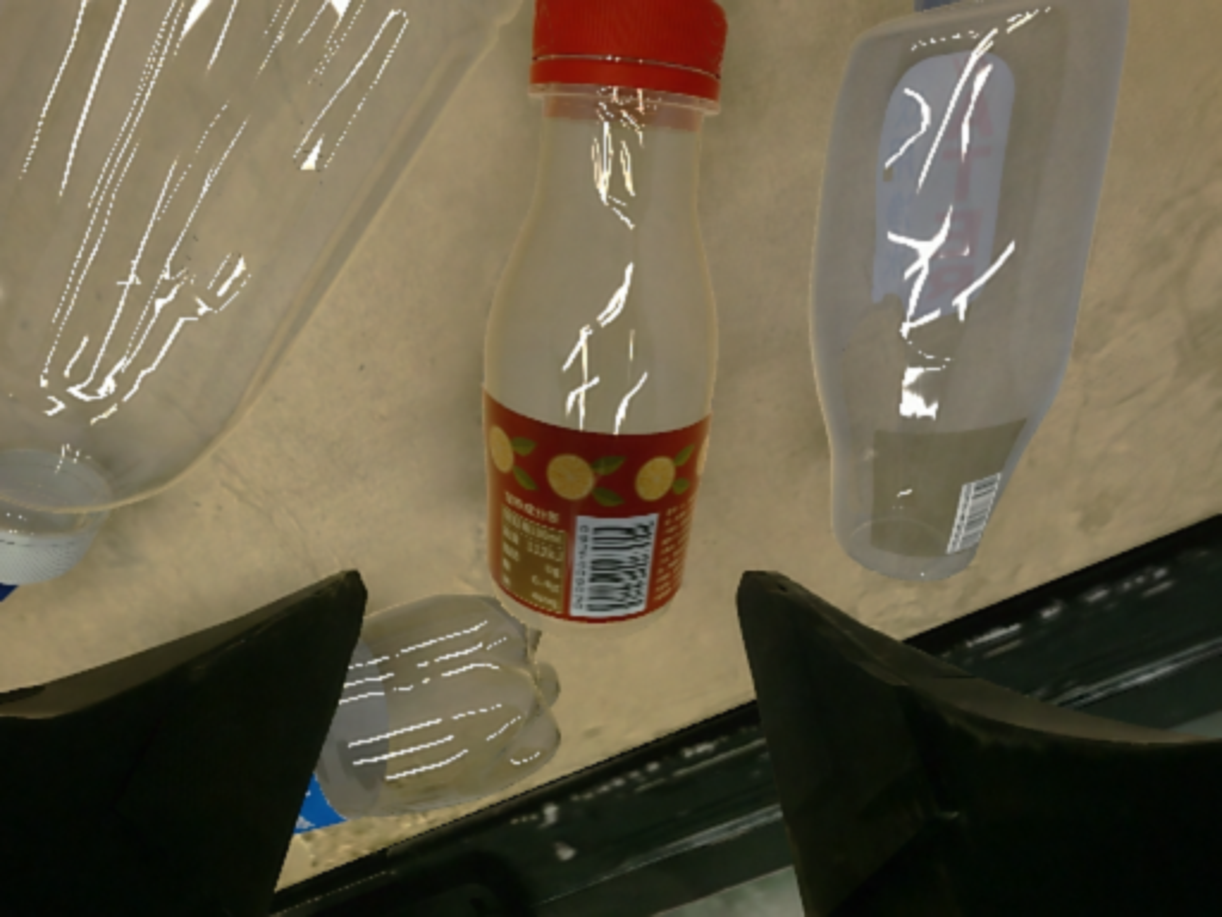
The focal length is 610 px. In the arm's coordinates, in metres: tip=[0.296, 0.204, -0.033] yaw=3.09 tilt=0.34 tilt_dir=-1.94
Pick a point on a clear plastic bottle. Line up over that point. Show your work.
Clear plastic bottle: pixel (963, 251)
Spot straight below the gripper: (560, 539)
Offset right in the picture ≈ 0.087 m
Offset up in the picture ≈ 0.068 m
Picture right, in the arm's axes = (cos(yaw), sin(yaw)) = (cos(3.09), sin(3.09)) = (-0.999, 0.052)
Picture up, in the arm's axes = (-sin(yaw), cos(yaw)) = (-0.052, -0.999)
Move = offset right × picture right + offset up × picture up = 0.087 × (-0.999, 0.052) + 0.068 × (-0.052, -0.999) = (-0.090, -0.063) m
Goal = tip + move = (0.296, 0.204) + (-0.090, -0.063) = (0.206, 0.141) m
Length of the move = √((-0.090)² + (-0.063)²) = 0.110 m
Lined up before moving (within 0.02 m)? 0.110 ≥ 0.02, so no
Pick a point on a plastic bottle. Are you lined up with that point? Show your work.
Plastic bottle: pixel (626, 206)
Spot straight below the gripper: (560, 539)
Offset right in the picture ≈ 0.015 m
Offset up in the picture ≈ 0.075 m
Picture right, in the arm's axes = (cos(yaw), sin(yaw)) = (cos(3.09), sin(3.09)) = (-0.999, 0.052)
Picture up, in the arm's axes = (-sin(yaw), cos(yaw)) = (-0.052, -0.999)
Move = offset right × picture right + offset up × picture up = 0.015 × (-0.999, 0.052) + 0.075 × (-0.052, -0.999) = (-0.019, -0.074) m
Goal = tip + move = (0.296, 0.204) + (-0.019, -0.074) = (0.277, 0.130) m
Length of the move = √((-0.019)² + (-0.074)²) = 0.076 m
Lined up (within 0.02 m)? 0.076 ≥ 0.02, so no
